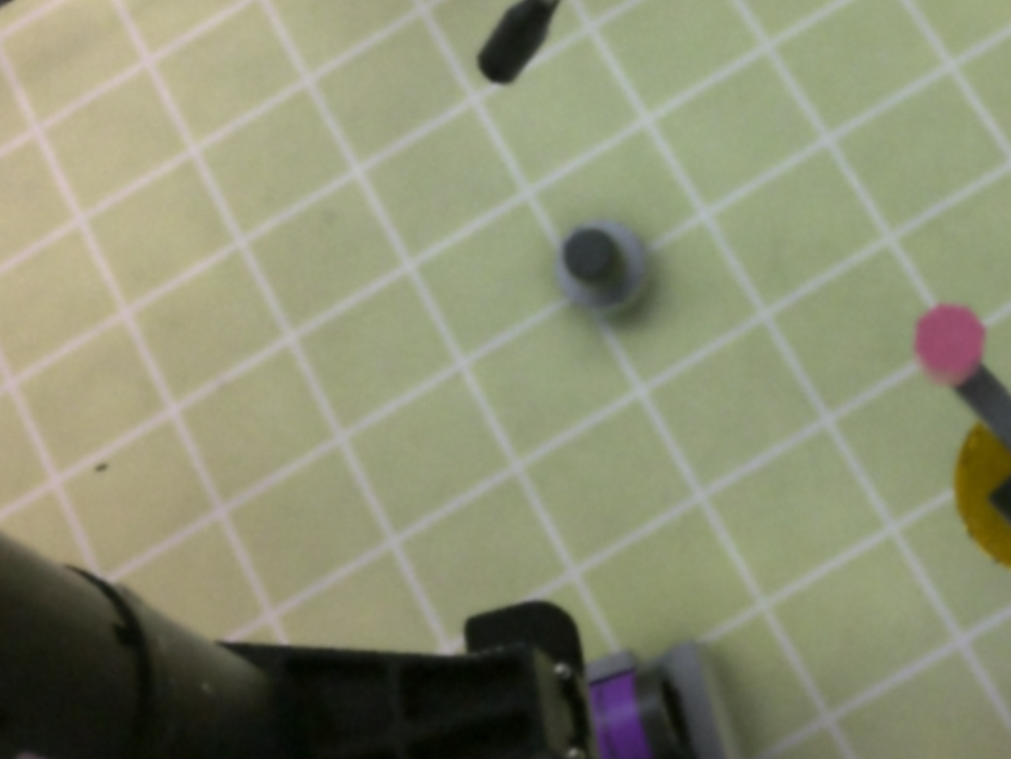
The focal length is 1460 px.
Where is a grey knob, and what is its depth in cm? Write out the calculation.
Pixel: (615, 267)
Edges: (555, 265), (649, 265)
Size in pixels = 649 - 555 = 94 px
Actual size ≈ 3.1 cm
Depth = focal length * actual size / size in pixels = 1460 * 3.1 / 94 = 48.1 cm
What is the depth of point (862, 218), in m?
0.475
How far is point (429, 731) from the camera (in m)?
0.259
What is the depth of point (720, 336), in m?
0.474
